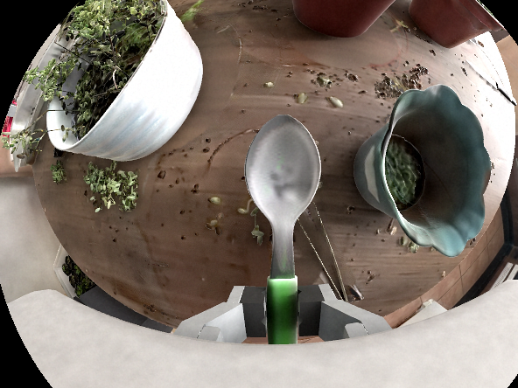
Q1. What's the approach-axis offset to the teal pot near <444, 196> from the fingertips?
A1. Approximately 6.2 cm

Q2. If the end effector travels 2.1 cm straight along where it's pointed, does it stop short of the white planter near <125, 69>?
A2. Yes

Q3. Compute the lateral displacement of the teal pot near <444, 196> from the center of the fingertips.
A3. Right by 15.8 cm

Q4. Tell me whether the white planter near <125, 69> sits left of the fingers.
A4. Yes

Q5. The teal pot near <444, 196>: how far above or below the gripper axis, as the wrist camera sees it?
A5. Up by 4.9 cm

